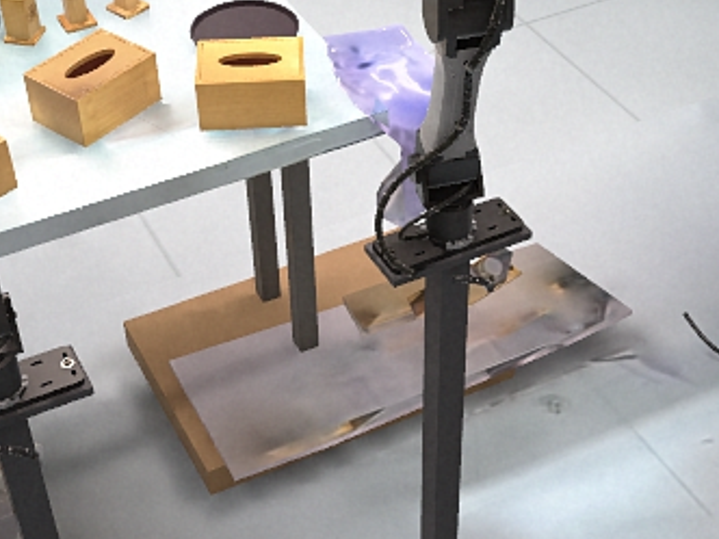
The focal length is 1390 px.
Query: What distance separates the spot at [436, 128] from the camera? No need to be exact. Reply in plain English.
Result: Somewhere near 173cm.
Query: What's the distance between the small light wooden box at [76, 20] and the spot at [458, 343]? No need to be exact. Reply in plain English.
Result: 86cm
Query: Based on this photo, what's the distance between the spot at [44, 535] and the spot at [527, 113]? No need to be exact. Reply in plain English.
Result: Around 197cm.
